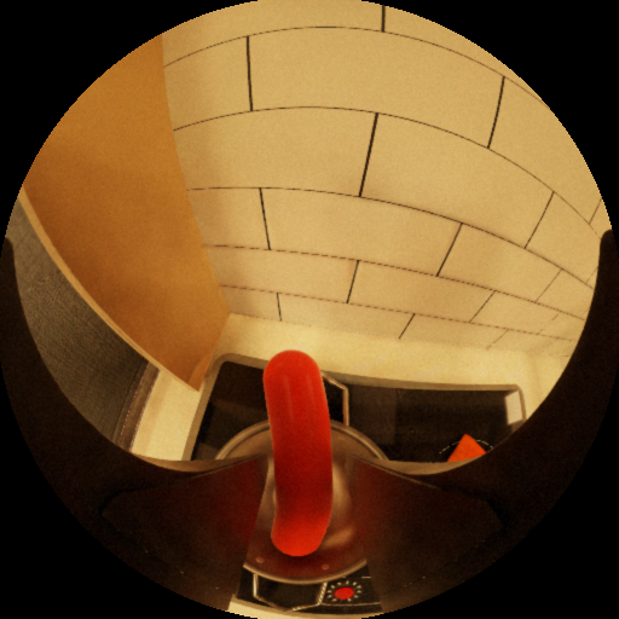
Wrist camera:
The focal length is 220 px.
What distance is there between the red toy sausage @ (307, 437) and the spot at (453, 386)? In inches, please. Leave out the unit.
5.1
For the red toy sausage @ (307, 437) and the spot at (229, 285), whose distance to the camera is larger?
spot at (229, 285)
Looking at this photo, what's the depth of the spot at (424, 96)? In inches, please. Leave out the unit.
1.7
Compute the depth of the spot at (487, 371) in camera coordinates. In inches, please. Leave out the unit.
5.6
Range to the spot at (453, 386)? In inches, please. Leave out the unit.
5.3
